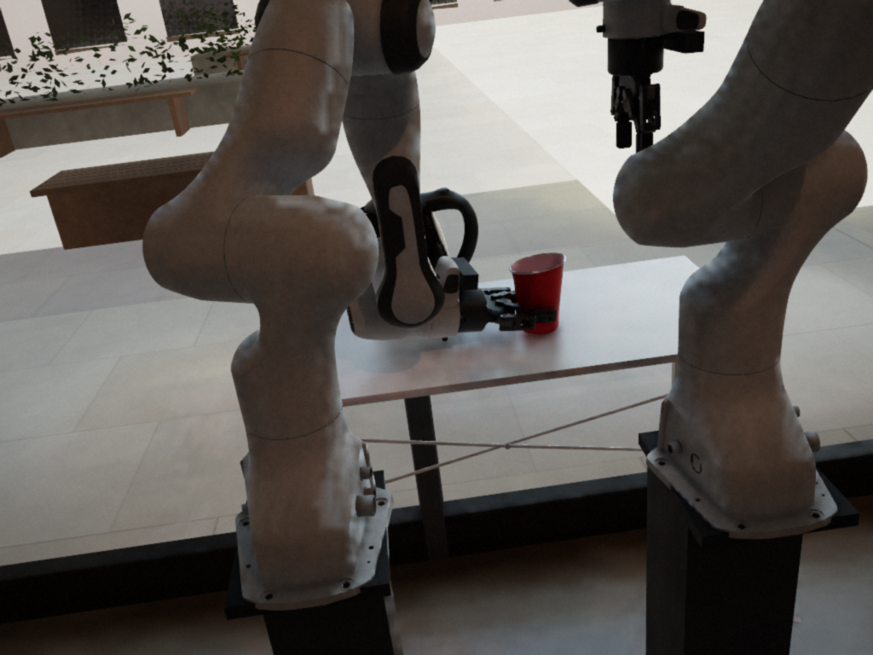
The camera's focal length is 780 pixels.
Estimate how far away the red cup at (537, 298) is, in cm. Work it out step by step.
Physical span ≈ 13.9 cm
Endpoints: (537, 254), (537, 334)
Span in pixels = 334 - 254 = 80 px
Depth = focal length * physical span / span in pixels = 780 * 13.9 / 80 = 135.5 cm
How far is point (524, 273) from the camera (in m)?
1.259
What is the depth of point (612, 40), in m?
1.046
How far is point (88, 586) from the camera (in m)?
1.854
